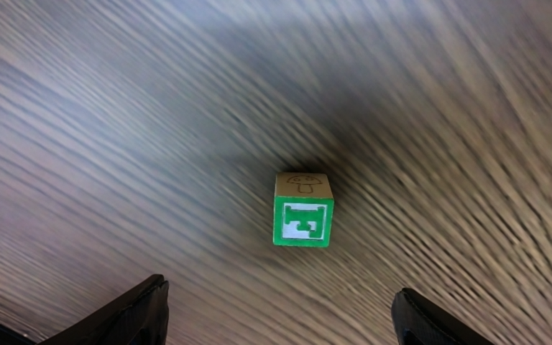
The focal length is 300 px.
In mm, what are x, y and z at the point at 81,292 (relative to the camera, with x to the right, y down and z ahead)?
(-143, 88, 218)

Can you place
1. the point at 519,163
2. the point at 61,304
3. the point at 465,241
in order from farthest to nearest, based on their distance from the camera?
1. the point at 61,304
2. the point at 465,241
3. the point at 519,163

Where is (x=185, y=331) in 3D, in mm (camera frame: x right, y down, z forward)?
(-71, 125, 231)

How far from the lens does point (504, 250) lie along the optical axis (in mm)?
190

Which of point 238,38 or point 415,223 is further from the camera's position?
point 415,223

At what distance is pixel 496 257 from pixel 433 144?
96 mm

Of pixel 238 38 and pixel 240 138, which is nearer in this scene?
pixel 238 38

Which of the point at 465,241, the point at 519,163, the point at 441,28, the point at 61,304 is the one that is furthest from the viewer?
the point at 61,304

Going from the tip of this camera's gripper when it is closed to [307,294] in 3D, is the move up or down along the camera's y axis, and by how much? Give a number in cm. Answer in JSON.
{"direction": "down", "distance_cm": 4.7}

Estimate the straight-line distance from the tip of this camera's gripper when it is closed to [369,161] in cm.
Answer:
10.2

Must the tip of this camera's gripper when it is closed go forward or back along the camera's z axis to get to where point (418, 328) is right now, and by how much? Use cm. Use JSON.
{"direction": "back", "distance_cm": 2.1}

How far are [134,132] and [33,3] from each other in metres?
0.073

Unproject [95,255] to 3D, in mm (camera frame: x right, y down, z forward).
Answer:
(-124, 57, 204)

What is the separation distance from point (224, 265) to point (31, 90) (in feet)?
0.497

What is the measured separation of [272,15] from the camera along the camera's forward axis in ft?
0.461

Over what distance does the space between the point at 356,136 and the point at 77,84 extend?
0.498 ft

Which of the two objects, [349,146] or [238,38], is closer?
[238,38]

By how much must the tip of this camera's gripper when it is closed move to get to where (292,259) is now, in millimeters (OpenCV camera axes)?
(10, 19, 104)

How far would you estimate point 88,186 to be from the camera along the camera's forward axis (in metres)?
0.182

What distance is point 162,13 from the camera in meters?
0.142

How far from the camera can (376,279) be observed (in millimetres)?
203

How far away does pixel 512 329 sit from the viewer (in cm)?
21.8

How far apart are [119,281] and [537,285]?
0.952ft

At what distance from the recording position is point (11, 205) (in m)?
0.189

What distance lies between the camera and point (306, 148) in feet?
0.547

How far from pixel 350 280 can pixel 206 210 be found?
10.9 cm

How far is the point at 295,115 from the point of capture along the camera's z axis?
0.159 m
